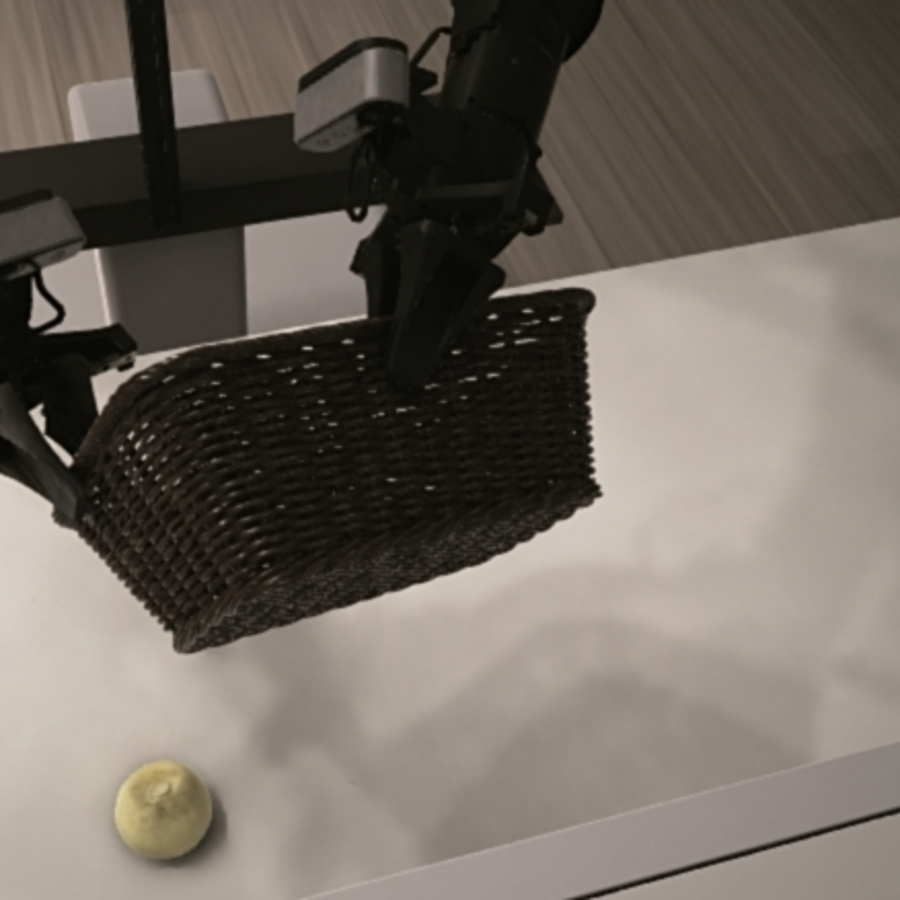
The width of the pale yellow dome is 6.1 centimetres.
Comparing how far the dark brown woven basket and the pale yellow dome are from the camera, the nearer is the dark brown woven basket.
